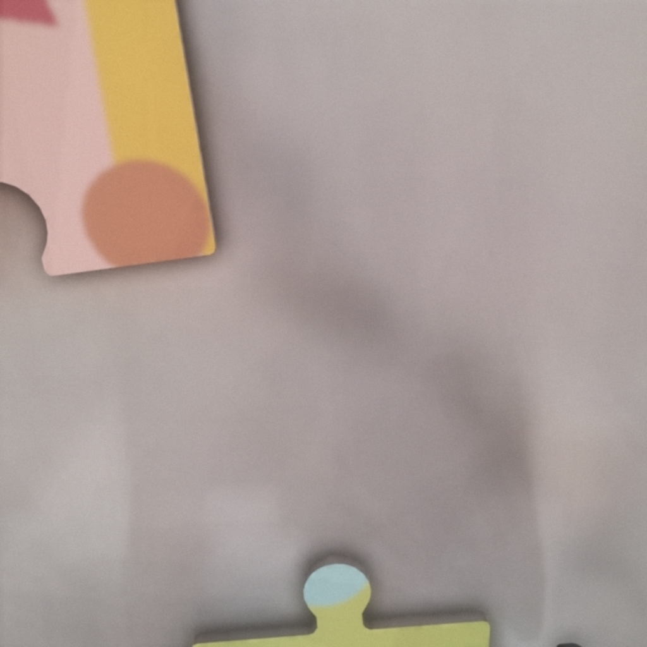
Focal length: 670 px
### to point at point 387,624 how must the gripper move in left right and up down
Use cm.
Right 0.8 cm, then up 0.7 cm.

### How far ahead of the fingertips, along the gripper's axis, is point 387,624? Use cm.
0.5 cm.

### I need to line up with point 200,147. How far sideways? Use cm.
Left 1.8 cm.

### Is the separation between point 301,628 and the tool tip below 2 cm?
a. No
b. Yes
b. Yes

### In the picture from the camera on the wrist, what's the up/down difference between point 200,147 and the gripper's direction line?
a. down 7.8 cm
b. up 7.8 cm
b. up 7.8 cm

